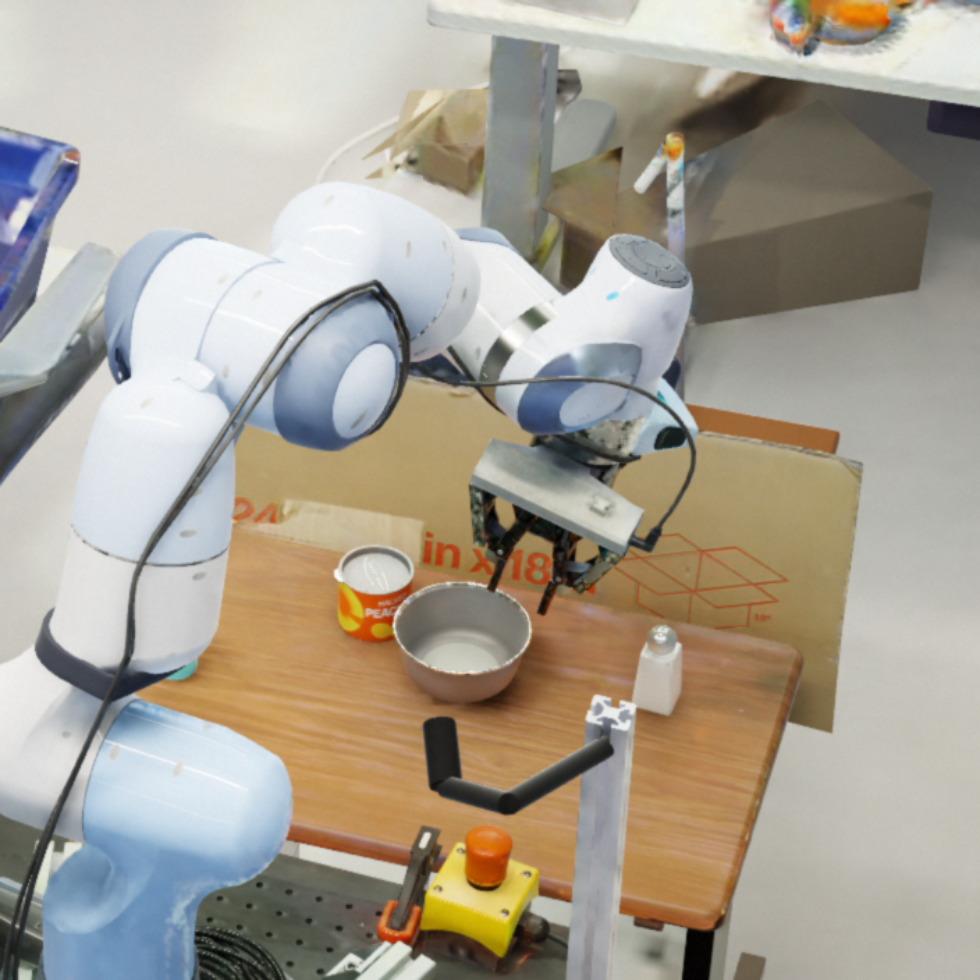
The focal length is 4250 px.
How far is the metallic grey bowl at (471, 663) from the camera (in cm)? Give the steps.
Actual size ≈ 11.8 cm
Edges: (397, 642), (530, 642)
Size in the image = 530 - 397 = 133 px
Distance from the camera = focal length · actual size / size in the image = 4250 · 11.8 / 133 = 377.1 cm
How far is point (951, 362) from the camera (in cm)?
523.2
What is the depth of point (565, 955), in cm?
340.9
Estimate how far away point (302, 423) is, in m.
2.851
